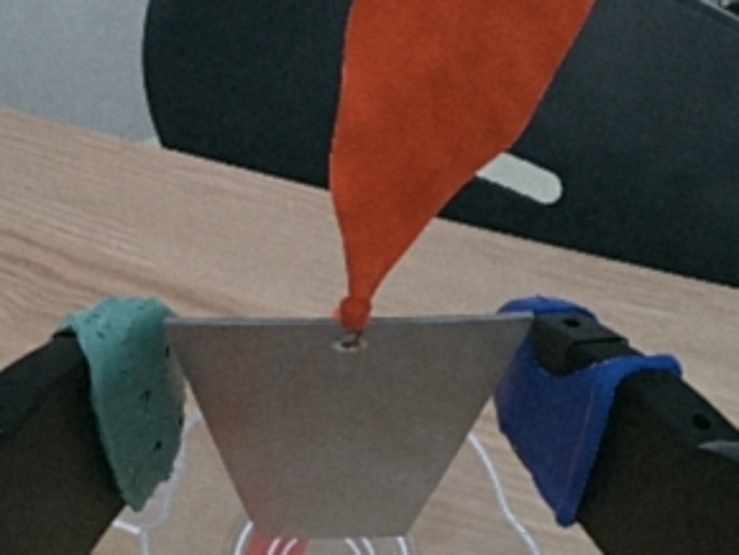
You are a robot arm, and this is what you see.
Between point (269,341) and point (384,310), what's closest to the camera? Should be point (269,341).
In this picture, how far from the camera is point (505,200) (metres)? Depth: 0.448 m.
Looking at this photo, what's the depth of point (323,494) (metres)? Estimated at 0.156 m.
is point (343,21) closer than 0.2 m to the camera
Write 1 for yes and 0 for no. 0
